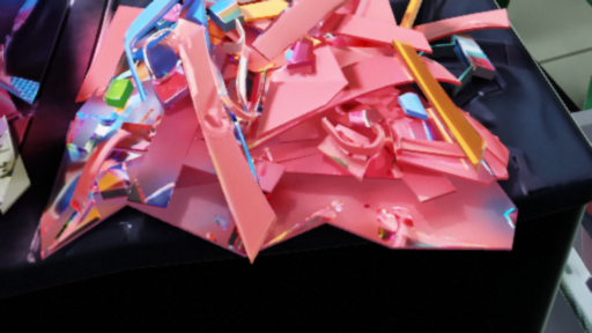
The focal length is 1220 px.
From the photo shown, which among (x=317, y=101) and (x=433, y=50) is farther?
(x=433, y=50)

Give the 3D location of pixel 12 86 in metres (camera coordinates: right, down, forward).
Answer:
(-0.201, -0.057, 0.868)

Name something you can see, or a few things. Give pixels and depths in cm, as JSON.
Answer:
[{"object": "flat pink scrap", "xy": [294, 91], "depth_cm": 82.9}]

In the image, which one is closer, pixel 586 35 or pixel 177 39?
pixel 177 39

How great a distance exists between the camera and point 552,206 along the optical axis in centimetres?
82.2

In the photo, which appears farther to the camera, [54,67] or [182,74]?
[54,67]

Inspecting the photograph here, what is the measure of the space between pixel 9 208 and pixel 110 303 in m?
0.092

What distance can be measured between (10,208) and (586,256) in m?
0.675

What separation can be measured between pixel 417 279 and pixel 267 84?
172mm

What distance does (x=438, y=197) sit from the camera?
0.778m

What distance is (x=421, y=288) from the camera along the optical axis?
2.842 feet

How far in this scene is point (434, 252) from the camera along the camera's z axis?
836 millimetres

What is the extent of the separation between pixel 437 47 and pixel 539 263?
174 mm

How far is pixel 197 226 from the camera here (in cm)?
77.6

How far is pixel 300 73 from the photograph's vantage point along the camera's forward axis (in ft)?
2.766

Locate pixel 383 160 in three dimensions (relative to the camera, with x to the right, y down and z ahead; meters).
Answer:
(0.057, -0.004, 0.804)

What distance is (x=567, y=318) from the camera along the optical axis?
3.822 feet

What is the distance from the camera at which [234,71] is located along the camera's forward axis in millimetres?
861
